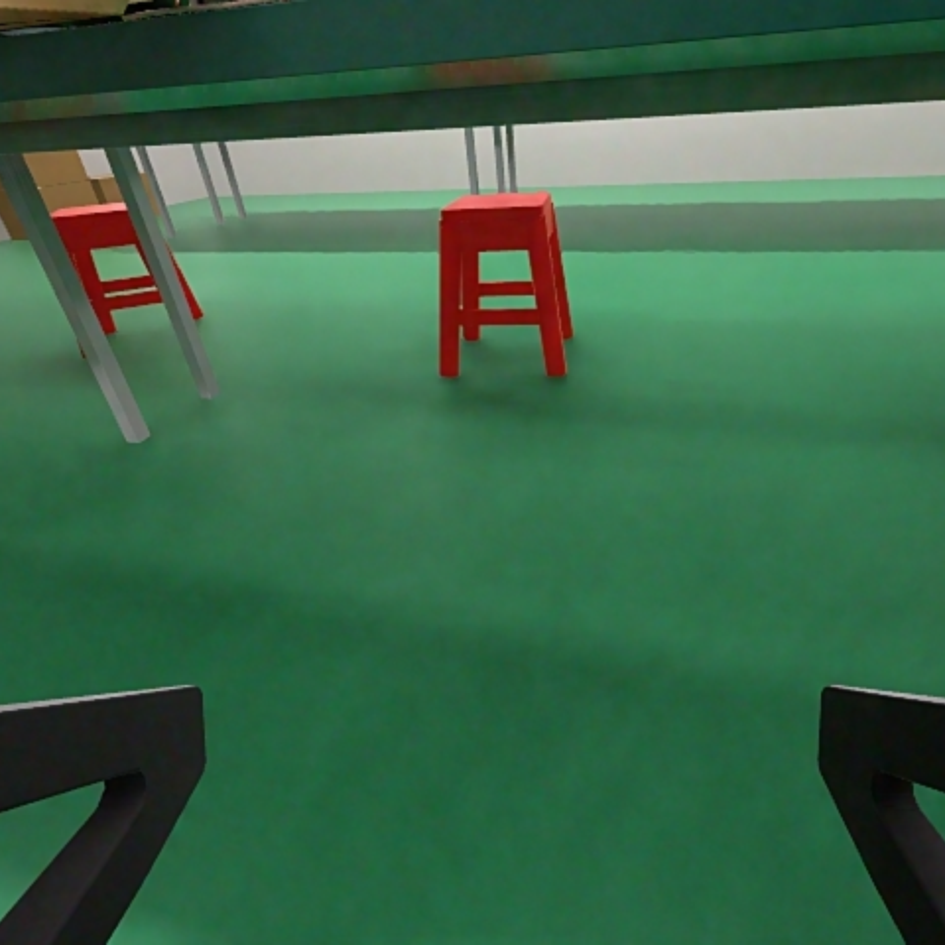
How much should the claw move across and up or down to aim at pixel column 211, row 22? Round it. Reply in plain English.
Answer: In the wrist camera view, aligning the jaws with pixel column 211, row 22 takes a move of 13 cm to the left and 21 cm up.
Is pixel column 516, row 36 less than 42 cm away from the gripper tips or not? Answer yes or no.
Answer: Yes.
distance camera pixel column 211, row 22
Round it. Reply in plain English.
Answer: The z-distance from the camera to pixel column 211, row 22 is 25 cm.
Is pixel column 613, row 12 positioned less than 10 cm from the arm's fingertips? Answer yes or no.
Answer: No.
